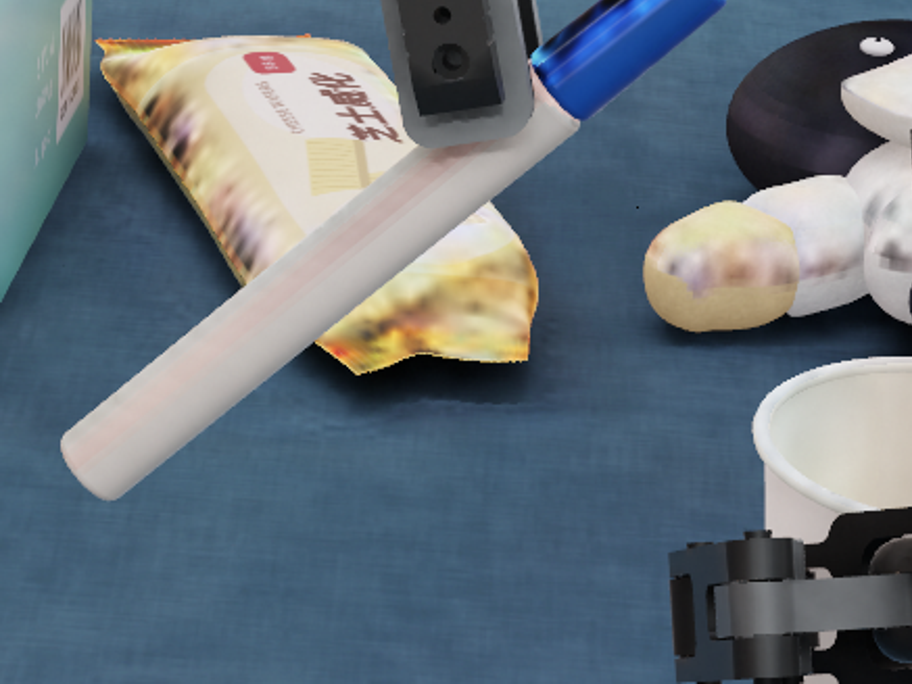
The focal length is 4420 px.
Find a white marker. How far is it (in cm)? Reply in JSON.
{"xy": [136, 413], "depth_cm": 76.4}
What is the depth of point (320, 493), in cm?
100.9
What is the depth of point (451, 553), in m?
0.988
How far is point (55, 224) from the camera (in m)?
1.131
